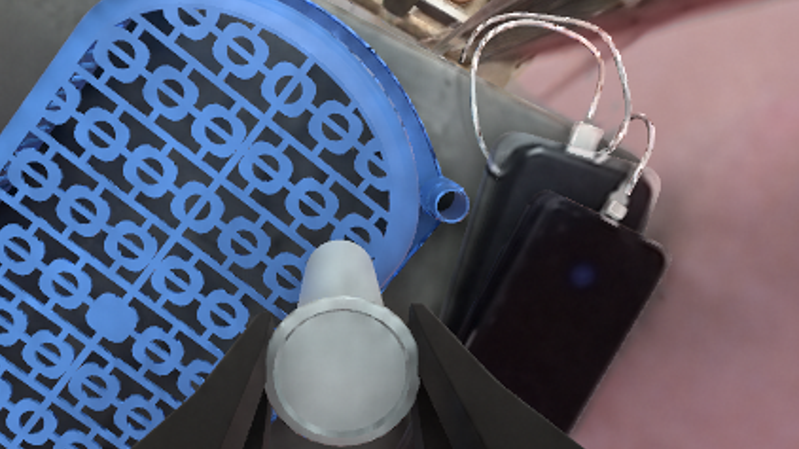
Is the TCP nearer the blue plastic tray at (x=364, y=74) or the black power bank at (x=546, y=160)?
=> The blue plastic tray.
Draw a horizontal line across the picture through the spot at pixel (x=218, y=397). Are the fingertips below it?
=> No.
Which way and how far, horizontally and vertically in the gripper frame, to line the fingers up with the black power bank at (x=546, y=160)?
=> Right: 0.108 m, then down: 0.035 m.
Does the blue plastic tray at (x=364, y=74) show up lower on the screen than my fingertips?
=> No.
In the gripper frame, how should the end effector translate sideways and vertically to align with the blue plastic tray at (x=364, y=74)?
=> Right: 0.012 m, then up: 0.017 m.
